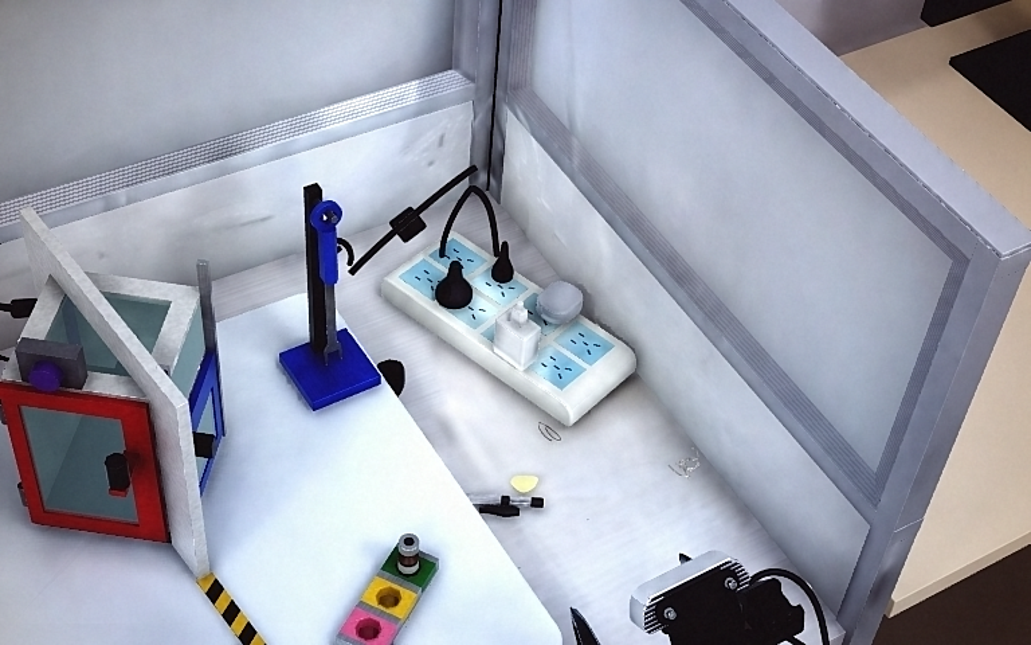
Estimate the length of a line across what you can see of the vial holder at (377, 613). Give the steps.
Physical span ~ 3.8 cm
Edge pixels: (367, 588), (409, 615)
Span in pixels = sqrt((409 - 367)**2 + (615 - 588)**2) = 50 px
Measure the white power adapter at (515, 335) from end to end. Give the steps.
Physical span ~ 5.3 cm
Edge pixels: (500, 315), (533, 361)
Span in pixels = sqrt((533 - 500)**2 + (361 - 315)**2) = 57 px
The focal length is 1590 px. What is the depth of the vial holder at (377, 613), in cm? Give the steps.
Distance from the camera = focal length * physical span / span in pixels = 1590 * 3.8 / 50 = 120.8 cm
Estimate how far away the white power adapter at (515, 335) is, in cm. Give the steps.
Distance from the camera = focal length * physical span / span in pixels = 1590 * 5.3 / 57 = 147.8 cm
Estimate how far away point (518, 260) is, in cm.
159.3
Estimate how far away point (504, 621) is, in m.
1.229
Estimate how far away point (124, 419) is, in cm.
114.3
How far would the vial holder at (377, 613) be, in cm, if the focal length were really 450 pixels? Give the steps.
Distance from the camera = focal length * physical span / span in pixels = 450 * 3.8 / 50 = 34.2 cm
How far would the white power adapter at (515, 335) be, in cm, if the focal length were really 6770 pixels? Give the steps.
Distance from the camera = focal length * physical span / span in pixels = 6770 * 5.3 / 57 = 629.5 cm
